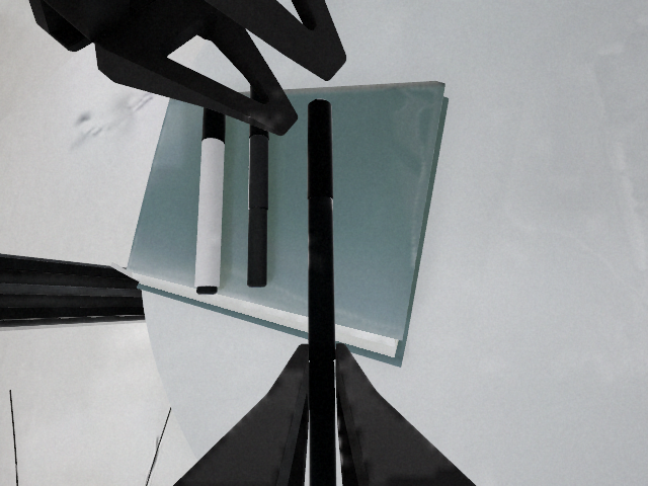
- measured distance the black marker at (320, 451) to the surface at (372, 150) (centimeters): 15.1
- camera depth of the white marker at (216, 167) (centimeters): 21.6
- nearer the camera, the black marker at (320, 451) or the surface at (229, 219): black marker at (320, 451)
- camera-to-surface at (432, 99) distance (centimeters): 18.0
